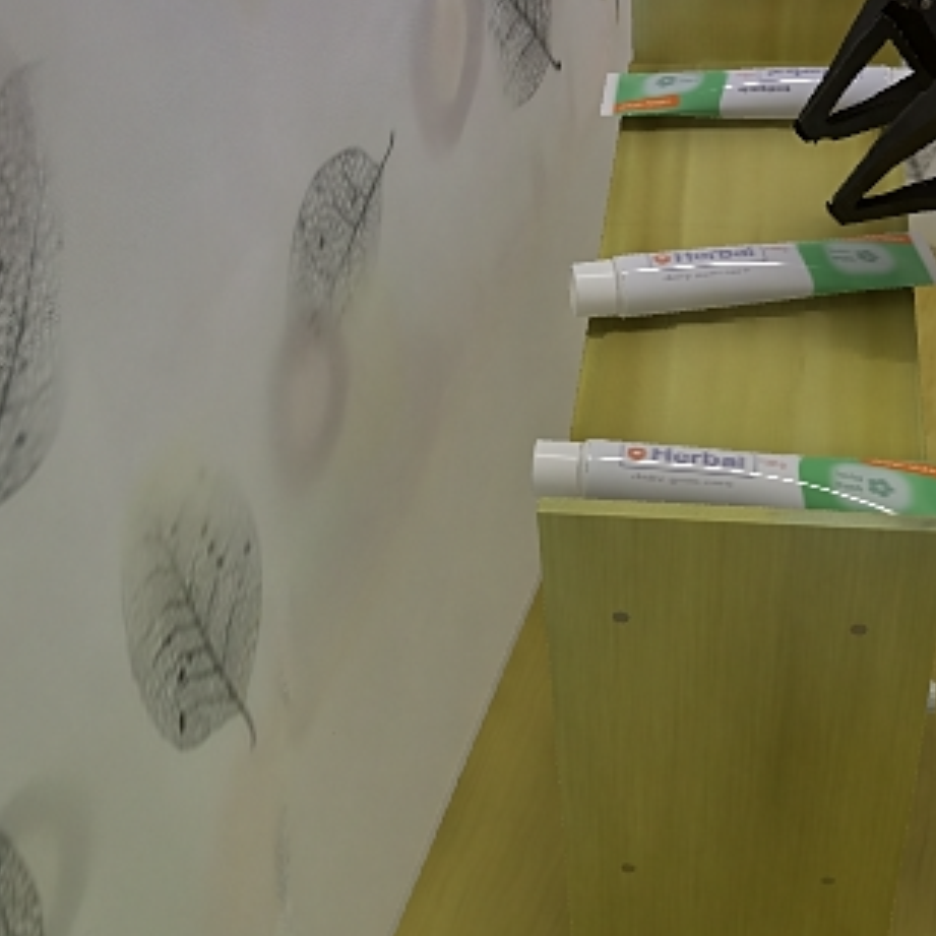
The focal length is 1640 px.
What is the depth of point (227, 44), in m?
0.581
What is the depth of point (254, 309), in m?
0.624
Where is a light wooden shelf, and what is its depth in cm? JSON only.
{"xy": [718, 757], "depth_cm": 68.2}
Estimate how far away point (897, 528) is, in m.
0.583
